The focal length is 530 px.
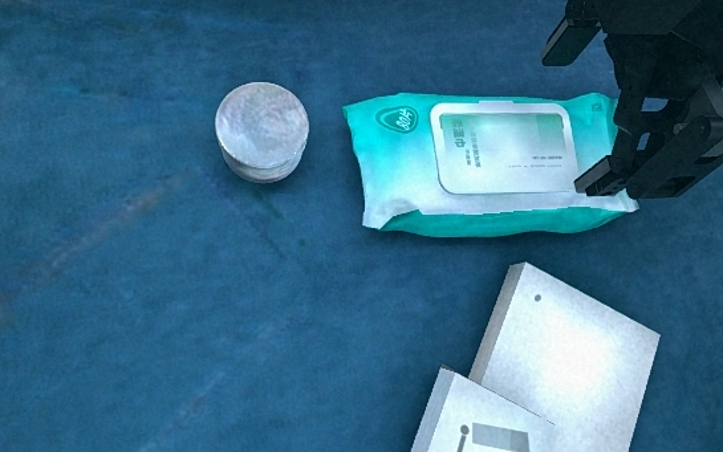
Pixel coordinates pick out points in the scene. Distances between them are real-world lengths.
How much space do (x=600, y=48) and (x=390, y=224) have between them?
0.249 meters

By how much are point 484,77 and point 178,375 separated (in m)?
0.310

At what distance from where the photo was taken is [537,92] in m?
0.425

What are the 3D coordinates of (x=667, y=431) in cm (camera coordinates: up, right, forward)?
(-14.8, 22.0, 38.4)

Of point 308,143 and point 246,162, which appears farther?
point 308,143

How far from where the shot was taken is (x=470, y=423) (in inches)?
12.04

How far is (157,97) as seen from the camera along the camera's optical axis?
36.8 centimetres

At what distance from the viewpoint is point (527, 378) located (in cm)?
34.7

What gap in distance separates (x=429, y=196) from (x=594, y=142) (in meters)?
0.132

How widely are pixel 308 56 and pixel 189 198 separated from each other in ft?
0.450

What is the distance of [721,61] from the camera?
0.223 m

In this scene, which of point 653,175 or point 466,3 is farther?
point 466,3

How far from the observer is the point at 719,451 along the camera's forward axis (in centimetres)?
38.8

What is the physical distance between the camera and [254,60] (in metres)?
0.387

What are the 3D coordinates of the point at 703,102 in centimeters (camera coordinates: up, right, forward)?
(5.4, 15.0, 23.2)

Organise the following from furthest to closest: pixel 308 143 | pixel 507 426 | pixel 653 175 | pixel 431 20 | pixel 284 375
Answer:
pixel 431 20
pixel 308 143
pixel 284 375
pixel 507 426
pixel 653 175

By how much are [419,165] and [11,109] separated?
0.882 ft

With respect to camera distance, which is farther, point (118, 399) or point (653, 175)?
point (118, 399)

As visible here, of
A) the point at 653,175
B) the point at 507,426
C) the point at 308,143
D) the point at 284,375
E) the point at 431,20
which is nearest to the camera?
the point at 653,175

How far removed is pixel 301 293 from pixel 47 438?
0.170 metres

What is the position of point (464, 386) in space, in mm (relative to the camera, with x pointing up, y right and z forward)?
(-93, 60, 309)

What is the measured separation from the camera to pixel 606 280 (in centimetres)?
40.1

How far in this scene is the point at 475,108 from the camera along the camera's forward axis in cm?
35.7
